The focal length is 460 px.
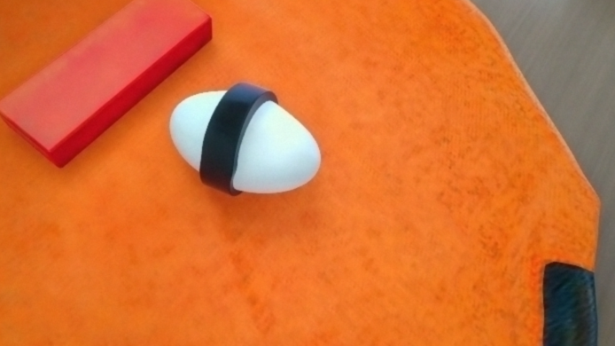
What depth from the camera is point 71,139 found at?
163mm

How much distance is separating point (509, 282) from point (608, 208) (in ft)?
0.221

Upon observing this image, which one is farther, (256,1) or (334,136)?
(256,1)

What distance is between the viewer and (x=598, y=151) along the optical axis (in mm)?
223

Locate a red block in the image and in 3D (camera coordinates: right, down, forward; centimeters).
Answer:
(152, 41), at (-6.2, -5.3, 18.3)

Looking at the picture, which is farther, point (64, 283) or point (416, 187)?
point (416, 187)

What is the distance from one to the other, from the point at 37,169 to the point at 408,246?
0.480ft

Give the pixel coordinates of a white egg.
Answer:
(214, 128)

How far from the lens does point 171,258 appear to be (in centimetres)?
16.5

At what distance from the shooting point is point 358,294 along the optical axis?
0.172m

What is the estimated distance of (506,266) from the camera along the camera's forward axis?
188mm

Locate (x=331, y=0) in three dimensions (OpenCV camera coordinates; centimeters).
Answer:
(1.2, -8.6, 22.8)

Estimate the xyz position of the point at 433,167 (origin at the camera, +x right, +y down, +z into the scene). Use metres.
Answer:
(0.055, -0.002, 0.200)

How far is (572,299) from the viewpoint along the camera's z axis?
17.9 centimetres

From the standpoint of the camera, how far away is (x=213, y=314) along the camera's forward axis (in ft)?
0.525

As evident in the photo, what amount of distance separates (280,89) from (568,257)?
0.455 ft

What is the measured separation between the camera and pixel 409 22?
23.1 cm

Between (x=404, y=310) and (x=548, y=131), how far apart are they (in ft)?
0.373

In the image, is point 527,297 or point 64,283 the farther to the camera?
point 527,297
